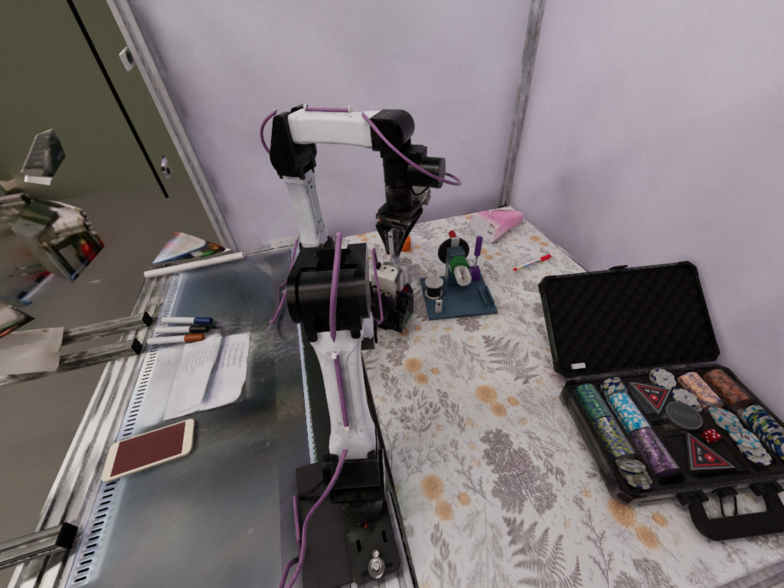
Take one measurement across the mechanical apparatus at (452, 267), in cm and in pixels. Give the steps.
Actual size ≈ 21.3 cm
Edge pixels: (446, 240), (463, 316)
Apparent size = sqrt((463 - 446)^2 + (316 - 240)^2) = 78 px
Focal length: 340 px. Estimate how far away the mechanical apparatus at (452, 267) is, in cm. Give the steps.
Distance from the camera = focal length * actual size / apparent size = 340 * 21.3 / 78 = 92.8 cm
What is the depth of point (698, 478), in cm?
53.8
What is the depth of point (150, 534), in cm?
55.8
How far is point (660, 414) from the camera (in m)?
0.620
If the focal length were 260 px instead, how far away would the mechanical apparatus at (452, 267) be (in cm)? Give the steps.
Distance from the camera = focal length * actual size / apparent size = 260 * 21.3 / 78 = 71.0 cm
